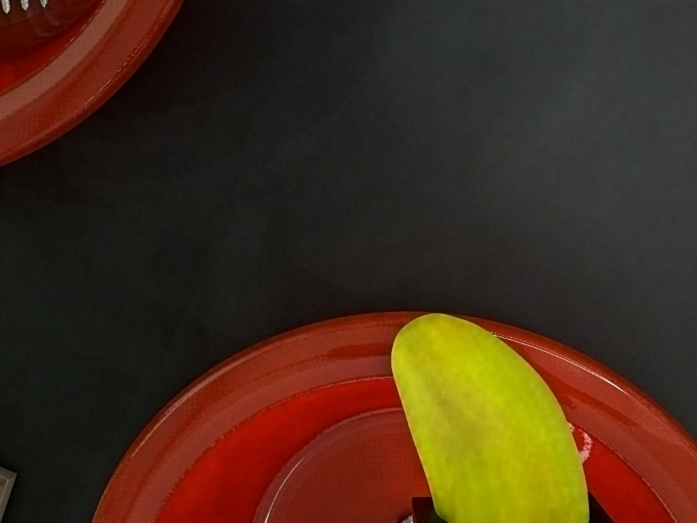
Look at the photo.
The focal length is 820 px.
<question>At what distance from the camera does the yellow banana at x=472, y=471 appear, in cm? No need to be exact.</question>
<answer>It's about 14 centimetres away.</answer>
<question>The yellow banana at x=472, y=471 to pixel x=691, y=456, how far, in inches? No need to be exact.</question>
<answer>Roughly 3 inches in a straight line.</answer>
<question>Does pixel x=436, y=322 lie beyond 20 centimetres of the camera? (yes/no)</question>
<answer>No</answer>
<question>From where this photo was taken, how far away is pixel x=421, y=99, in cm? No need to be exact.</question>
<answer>About 24 centimetres from the camera.</answer>
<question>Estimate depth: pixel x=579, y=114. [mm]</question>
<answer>Pixel x=579, y=114 sits about 235 millimetres away.</answer>
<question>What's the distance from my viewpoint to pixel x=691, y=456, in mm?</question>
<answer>Roughly 192 millimetres from the viewpoint.</answer>
